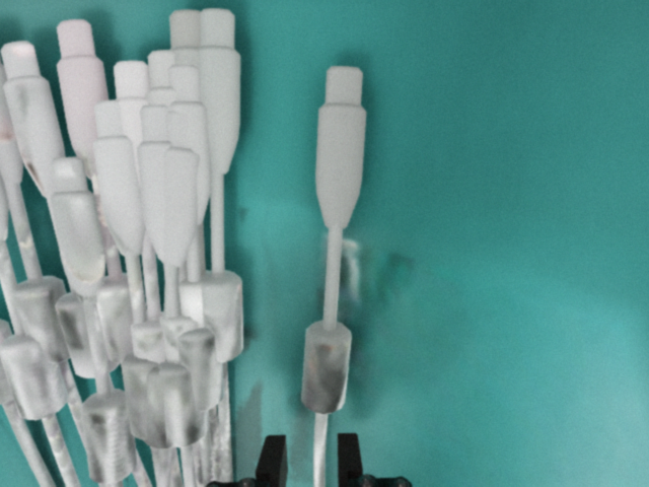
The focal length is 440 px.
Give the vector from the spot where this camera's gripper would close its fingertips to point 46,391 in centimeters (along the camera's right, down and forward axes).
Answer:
(-10.1, -2.1, 0.6)

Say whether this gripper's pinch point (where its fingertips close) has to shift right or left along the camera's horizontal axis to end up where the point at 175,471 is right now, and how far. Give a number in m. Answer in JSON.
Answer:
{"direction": "left", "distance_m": 0.056}

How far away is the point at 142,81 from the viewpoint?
14.6 centimetres

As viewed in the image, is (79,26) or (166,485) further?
(166,485)

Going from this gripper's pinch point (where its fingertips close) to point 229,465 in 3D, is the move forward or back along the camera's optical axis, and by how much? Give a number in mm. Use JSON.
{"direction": "forward", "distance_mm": 20}

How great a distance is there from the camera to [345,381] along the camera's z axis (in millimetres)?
162

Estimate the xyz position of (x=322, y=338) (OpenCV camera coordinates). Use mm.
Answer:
(-1, 33, 154)

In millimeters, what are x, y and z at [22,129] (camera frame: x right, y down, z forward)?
(-103, -39, 153)

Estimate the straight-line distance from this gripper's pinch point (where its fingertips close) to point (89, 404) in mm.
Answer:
84

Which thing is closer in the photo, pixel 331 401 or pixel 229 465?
pixel 331 401

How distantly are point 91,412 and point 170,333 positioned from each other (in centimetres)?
4.3

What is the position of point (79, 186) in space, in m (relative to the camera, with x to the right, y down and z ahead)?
(-0.084, -0.020, 0.153)

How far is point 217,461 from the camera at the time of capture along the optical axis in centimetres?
18.3

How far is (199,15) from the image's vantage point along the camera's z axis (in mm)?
143

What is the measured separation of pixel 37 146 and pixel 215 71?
68 millimetres

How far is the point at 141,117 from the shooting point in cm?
14.5

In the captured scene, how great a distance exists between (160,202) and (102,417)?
0.08 m

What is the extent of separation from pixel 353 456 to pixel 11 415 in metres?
0.14

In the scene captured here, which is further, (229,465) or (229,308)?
(229,465)

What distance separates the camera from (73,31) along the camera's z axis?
0.485 ft

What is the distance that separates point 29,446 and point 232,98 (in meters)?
0.17

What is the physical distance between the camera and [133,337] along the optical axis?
15.9 cm

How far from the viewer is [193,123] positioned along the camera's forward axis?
5.67 inches

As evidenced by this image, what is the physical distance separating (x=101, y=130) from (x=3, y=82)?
4.1 centimetres

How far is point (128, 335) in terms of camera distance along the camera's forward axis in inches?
6.47
